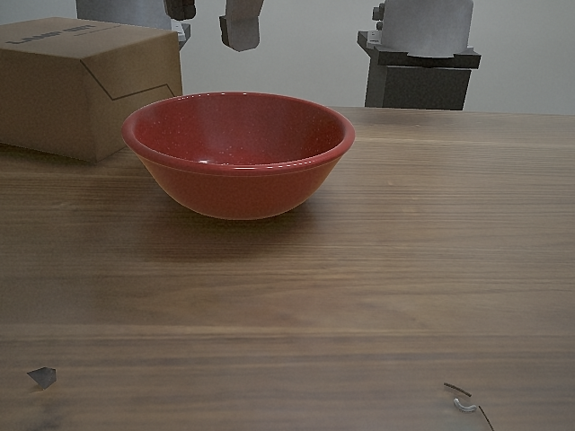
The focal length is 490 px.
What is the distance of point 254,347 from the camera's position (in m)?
0.24

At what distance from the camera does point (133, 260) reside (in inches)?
11.57

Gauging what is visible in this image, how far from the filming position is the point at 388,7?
809 mm

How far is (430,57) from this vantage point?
2.613ft

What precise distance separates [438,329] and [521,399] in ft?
0.16

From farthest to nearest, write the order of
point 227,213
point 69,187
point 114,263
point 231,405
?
point 69,187 > point 227,213 > point 114,263 > point 231,405

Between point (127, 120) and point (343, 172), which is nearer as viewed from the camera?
point (127, 120)

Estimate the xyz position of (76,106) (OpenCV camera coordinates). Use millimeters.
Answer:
(-166, -86, 389)

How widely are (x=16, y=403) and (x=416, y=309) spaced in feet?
0.64

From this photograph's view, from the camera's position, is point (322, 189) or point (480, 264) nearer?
point (480, 264)

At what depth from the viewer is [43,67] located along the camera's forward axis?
381mm

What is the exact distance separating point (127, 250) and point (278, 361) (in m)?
0.13

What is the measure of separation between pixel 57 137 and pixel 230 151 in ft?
0.47

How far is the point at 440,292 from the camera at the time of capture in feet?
0.92

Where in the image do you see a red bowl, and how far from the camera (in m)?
[221, 142], 0.418 m

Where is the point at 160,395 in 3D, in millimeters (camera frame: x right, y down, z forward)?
(-54, 77, 209)

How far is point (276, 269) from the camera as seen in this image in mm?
292

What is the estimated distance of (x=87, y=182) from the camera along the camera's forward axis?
382 mm
